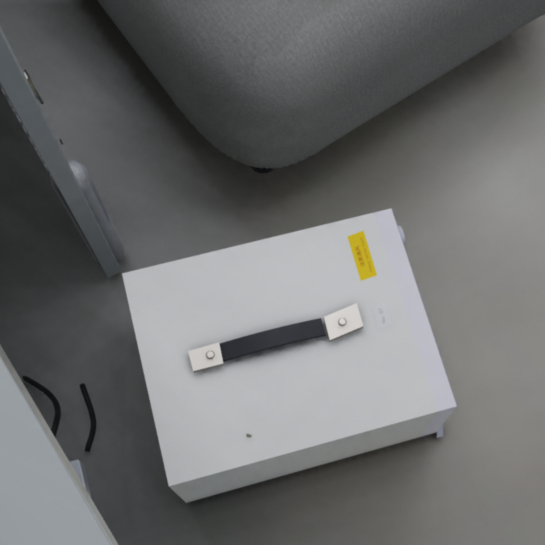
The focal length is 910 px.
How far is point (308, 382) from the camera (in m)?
1.00
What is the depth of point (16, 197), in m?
1.24
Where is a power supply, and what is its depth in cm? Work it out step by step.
Position in the image: (353, 372)
Edge pixels: (147, 389), (429, 321)
Span in pixels = √((429 - 147)² + (389 - 321)²) = 290 px
Physical span ≈ 31.9 cm
Depth = focal length · physical span / span in pixels = 910 · 31.9 / 290 = 100.1 cm
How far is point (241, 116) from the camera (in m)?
1.02
